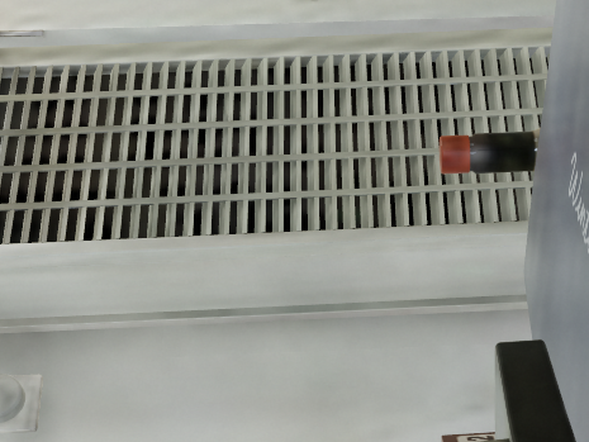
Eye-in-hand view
Quick one: point [91, 37] or point [61, 367], which is farther out from the camera?
=> point [91, 37]
Depth to point [393, 190], please.
=> 163 centimetres
Tell me the distance from the camera to point [174, 345].
=> 172 centimetres
If I'm looking through this camera, how far away is point [389, 397]?
=> 164 centimetres
Length of the straight line joining point [485, 421] and point [393, 190]?
=> 35 centimetres
Compute the depth of point [485, 421] in camera coordinates.
=> 161 centimetres
